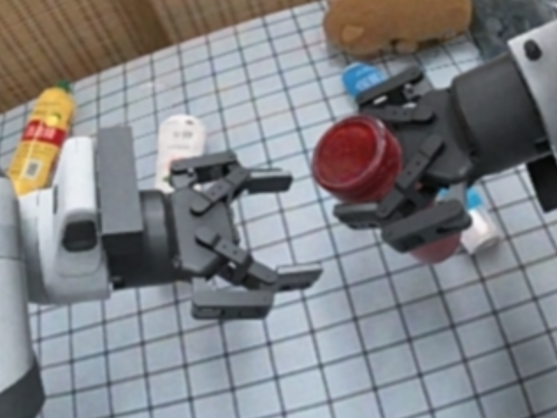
<question>What distance separates the spot at <16, 359> from the camera?</question>
<answer>0.262 meters</answer>
<question>What distance separates the spot at <436, 25> from the camera?</question>
<answer>0.658 meters</answer>
<question>What distance separates the spot at <364, 104> from the camera?</question>
<answer>0.415 meters</answer>
